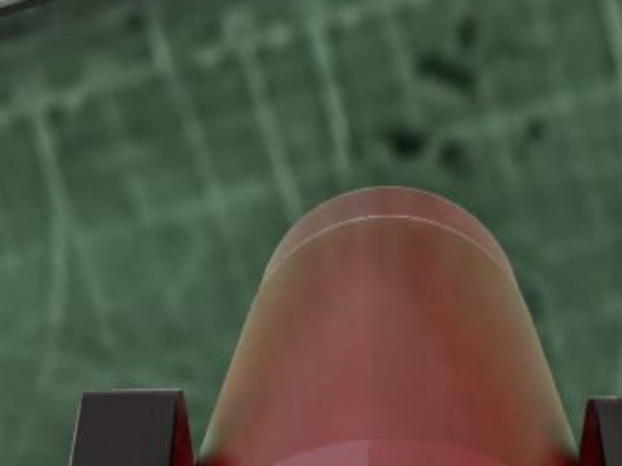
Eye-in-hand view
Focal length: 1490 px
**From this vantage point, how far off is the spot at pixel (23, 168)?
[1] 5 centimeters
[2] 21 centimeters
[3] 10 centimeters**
2

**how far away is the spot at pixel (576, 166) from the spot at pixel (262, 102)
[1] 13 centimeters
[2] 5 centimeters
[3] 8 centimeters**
2

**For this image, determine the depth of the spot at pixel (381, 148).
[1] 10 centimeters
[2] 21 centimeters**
2

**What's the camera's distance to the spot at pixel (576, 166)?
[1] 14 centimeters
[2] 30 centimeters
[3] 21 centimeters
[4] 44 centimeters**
3

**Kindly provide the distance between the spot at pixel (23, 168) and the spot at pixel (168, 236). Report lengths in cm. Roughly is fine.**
2 centimeters

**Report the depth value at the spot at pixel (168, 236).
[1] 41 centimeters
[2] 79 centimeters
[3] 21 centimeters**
3

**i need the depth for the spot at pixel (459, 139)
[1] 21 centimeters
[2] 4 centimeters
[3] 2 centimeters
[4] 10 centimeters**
1

